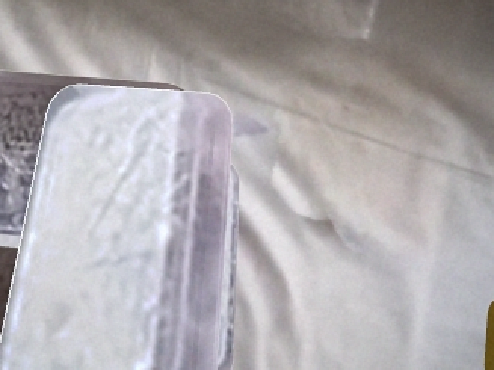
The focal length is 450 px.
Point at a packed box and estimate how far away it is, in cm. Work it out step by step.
Location: (109, 296)
Endpoints: (22, 225), (225, 238)
Size in pixels = √((225 - 22)² + (238 - 225)²) = 203 px
Actual size ≈ 8.3 cm
Distance from the camera = focal length × actual size / size in pixels = 450 × 8.3 / 203 = 18.4 cm
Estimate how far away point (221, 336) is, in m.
0.254
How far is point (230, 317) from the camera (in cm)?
25.8
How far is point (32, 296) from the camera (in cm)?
17.7
